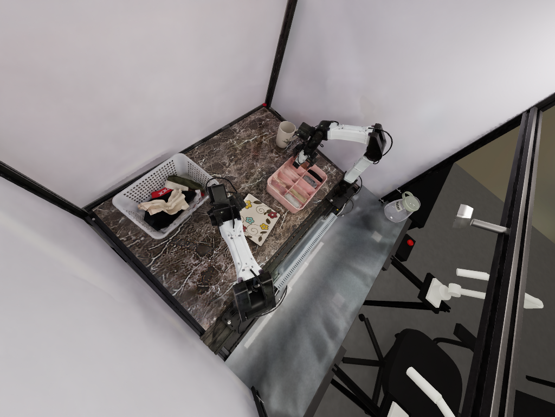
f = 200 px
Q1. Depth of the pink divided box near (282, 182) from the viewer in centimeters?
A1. It's 113.7 cm away.

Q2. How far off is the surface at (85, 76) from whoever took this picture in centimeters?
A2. The camera is 55.5 cm from the surface at (85, 76).

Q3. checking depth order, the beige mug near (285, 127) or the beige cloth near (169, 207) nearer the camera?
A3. The beige cloth.

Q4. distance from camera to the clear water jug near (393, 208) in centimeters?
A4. The depth is 116.1 cm.

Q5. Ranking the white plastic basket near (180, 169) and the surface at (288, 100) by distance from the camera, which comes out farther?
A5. The surface at (288, 100) lies farther out.

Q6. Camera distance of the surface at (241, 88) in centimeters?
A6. 109.1 cm or so.

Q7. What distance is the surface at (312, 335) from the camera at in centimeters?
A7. It's 86.4 cm away.

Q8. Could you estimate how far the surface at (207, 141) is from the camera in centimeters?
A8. Depth: 112.1 cm.

